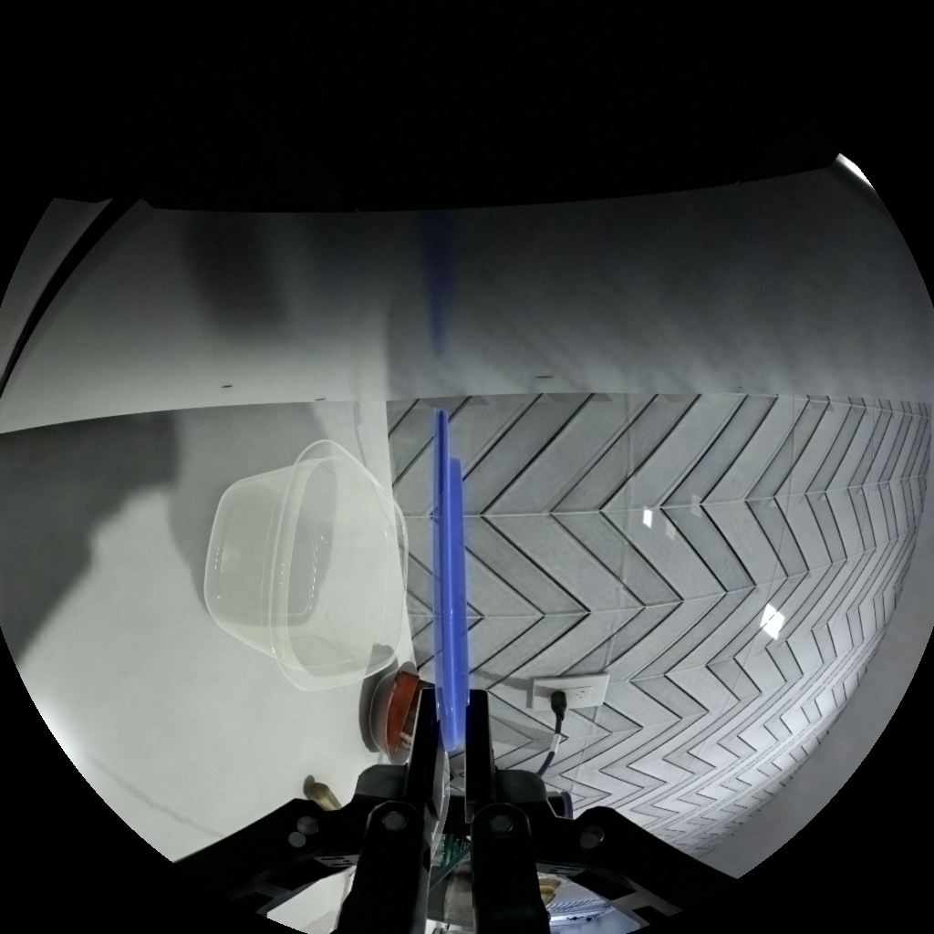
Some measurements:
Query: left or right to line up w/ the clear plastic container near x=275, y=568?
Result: Left
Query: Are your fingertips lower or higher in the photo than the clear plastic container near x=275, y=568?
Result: Lower
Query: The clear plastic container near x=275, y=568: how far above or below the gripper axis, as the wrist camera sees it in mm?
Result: 33 millimeters up
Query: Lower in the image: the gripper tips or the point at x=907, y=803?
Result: The point at x=907, y=803
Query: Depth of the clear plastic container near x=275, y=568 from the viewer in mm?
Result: 102 millimeters
